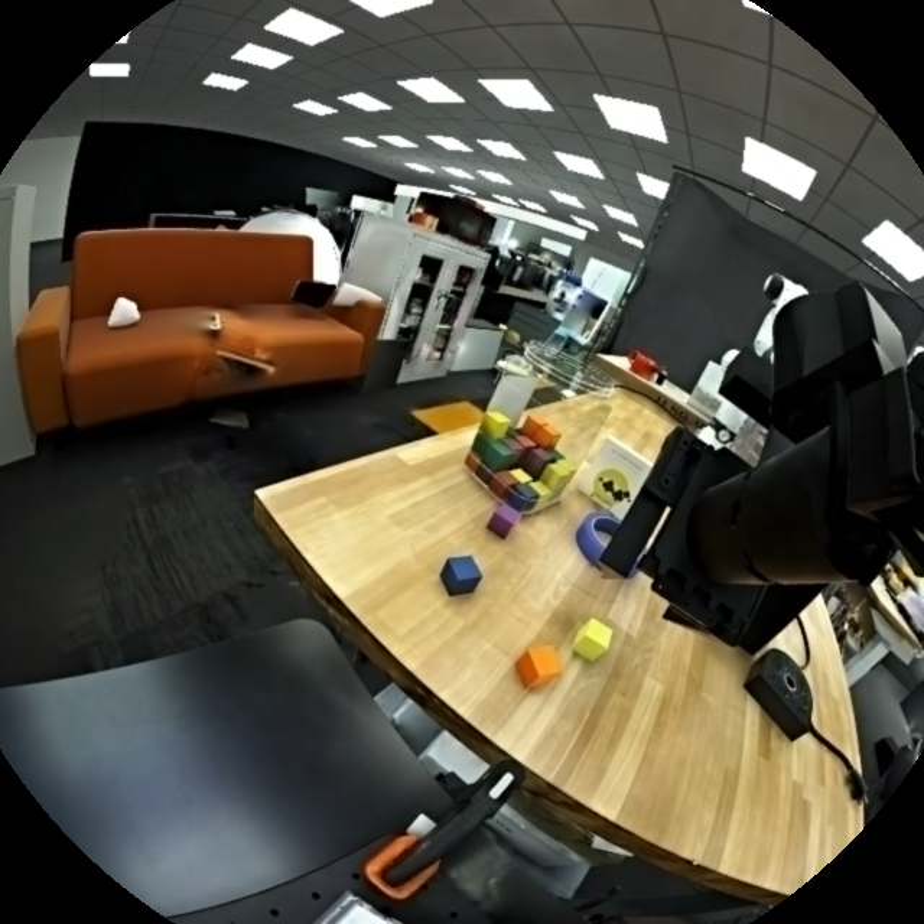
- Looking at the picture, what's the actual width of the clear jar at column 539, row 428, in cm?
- 14.2 cm
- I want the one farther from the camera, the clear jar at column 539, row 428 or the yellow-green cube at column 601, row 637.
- The clear jar
